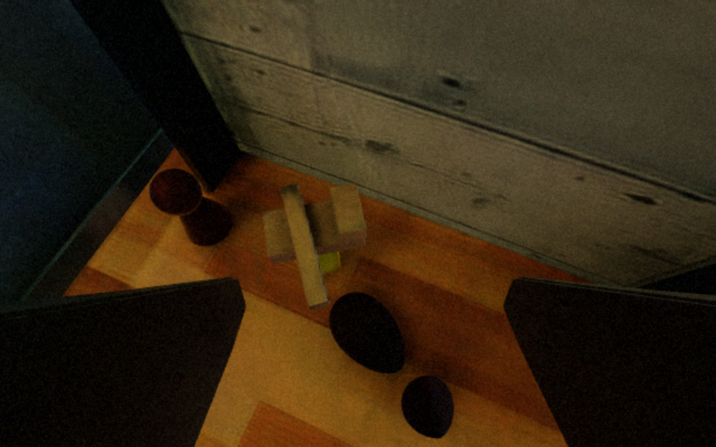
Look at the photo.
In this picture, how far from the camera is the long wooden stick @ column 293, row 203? Approx. 7.7 inches.
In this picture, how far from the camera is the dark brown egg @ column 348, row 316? Approx. 8.5 inches.
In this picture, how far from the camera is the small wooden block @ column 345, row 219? Approx. 7.4 inches.
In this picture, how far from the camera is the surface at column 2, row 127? Approx. 9.8 inches.
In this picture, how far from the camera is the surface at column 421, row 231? Approx. 11.0 inches.
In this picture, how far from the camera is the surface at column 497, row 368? Approx. 9.5 inches.
